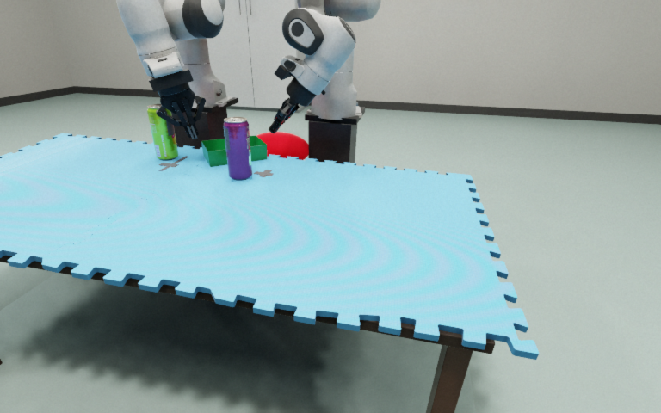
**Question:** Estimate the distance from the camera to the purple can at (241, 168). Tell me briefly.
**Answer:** Roughly 85.0 cm.

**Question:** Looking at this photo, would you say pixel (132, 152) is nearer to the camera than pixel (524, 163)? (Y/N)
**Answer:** Y

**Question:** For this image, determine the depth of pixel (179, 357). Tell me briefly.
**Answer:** Approximately 87.5 cm.

